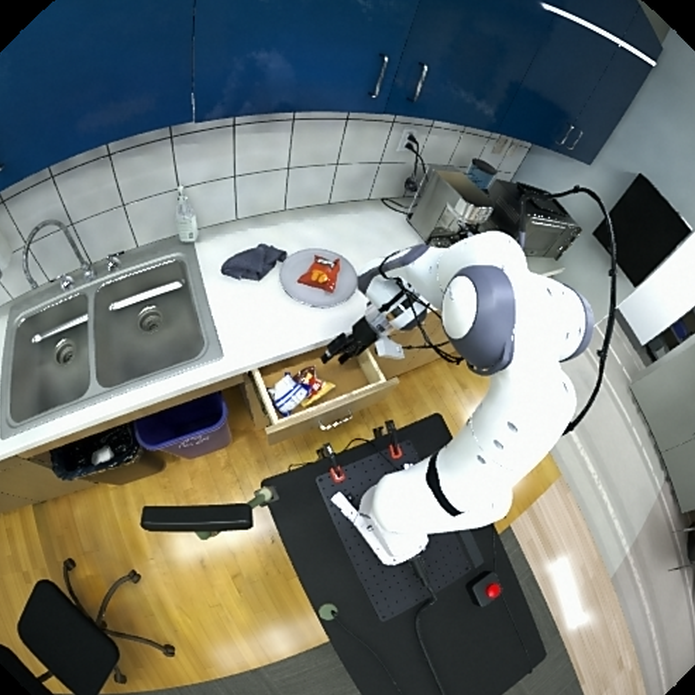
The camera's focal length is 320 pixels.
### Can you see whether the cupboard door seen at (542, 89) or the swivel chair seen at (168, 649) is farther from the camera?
the swivel chair

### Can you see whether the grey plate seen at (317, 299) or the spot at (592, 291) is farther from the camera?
the spot at (592, 291)

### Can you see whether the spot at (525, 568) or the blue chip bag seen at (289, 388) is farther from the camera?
the spot at (525, 568)

